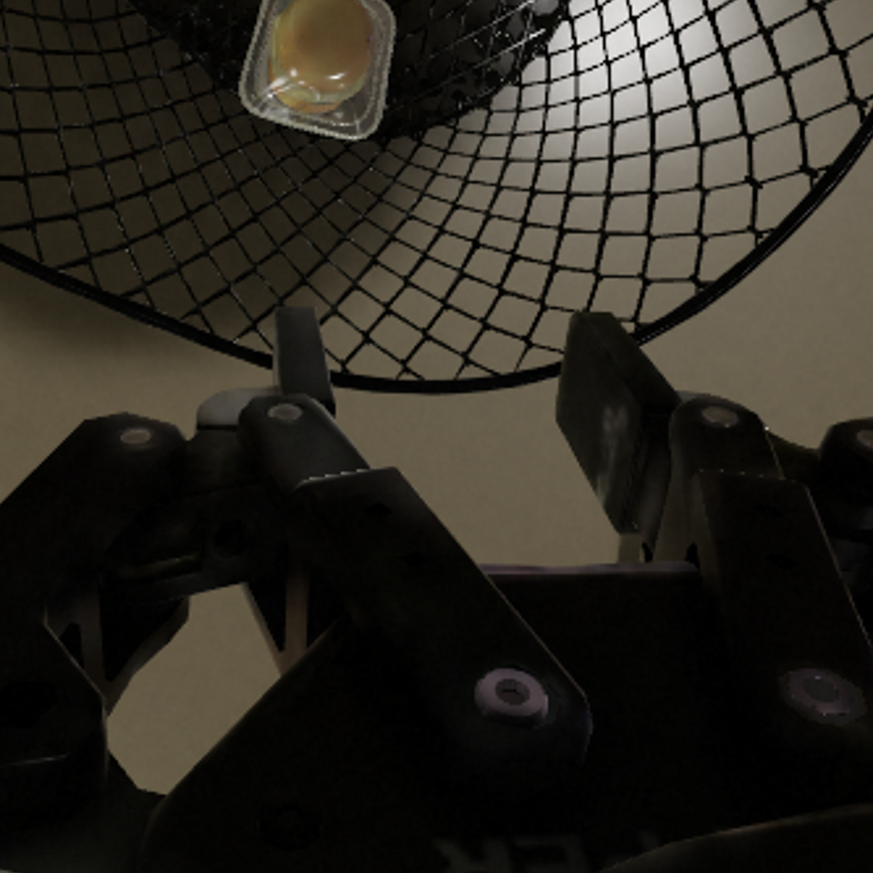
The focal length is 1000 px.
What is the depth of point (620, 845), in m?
0.07
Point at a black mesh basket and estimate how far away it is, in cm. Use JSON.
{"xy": [11, 258], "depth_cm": 18.2}
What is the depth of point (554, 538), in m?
0.36
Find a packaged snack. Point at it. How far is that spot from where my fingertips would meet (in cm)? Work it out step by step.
Where the fingertips would meet: at (436, 359), depth ≈ 17.7 cm
Packaged snack: at (310, 19), depth ≈ 23.6 cm
Forward = object depth - fingertip depth = 23.6 - 17.7 = 5.9 cm
Right of the fingertips ≈ -2.4 cm
Down from the fingertips ≈ -8.3 cm
Total distance = √(forward² + right² + down²) = √(5.9² + (-2.4)² + (-8.3)²) = 10.5 cm
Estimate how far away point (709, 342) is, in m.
0.32
